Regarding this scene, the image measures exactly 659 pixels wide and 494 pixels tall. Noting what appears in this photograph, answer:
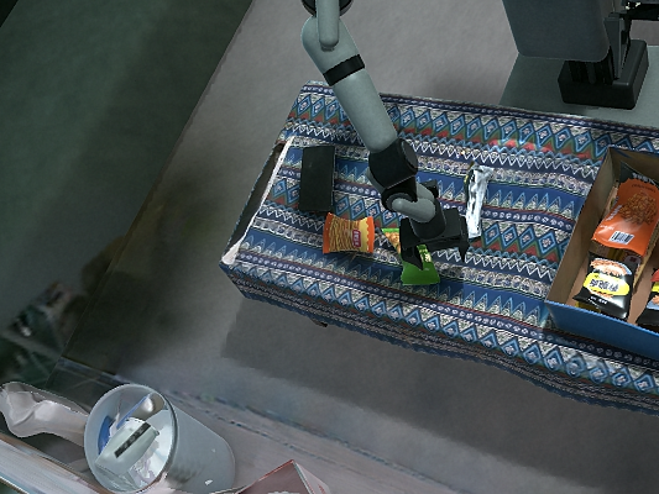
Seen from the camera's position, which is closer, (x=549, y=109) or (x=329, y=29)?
(x=329, y=29)

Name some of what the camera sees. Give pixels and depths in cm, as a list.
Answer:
- black smartphone (318, 192): 168.9 cm
- black snack bag (613, 287): 127.9 cm
- silver foil snack packet (476, 195): 152.2 cm

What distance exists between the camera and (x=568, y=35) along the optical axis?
4.561ft

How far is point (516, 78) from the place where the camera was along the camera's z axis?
1.869m

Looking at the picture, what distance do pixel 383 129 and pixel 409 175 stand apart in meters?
0.082

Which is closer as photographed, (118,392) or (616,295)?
(616,295)

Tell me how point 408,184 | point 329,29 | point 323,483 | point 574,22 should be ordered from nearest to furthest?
point 329,29
point 408,184
point 574,22
point 323,483

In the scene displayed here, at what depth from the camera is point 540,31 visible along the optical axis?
141.1 centimetres

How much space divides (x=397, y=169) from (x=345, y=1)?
26.0cm

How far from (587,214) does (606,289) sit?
144 mm

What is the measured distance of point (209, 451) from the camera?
181.5 centimetres

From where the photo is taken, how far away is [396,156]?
3.937 feet

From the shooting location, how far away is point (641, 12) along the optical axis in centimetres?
101.6

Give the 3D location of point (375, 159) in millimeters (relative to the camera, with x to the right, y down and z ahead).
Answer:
(70, -134, 1218)

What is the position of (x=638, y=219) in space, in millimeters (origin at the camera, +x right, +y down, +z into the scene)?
(509, -46, 1303)

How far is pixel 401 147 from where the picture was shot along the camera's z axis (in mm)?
1210

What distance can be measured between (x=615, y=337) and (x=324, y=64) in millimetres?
636

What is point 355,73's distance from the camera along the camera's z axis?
119.2cm
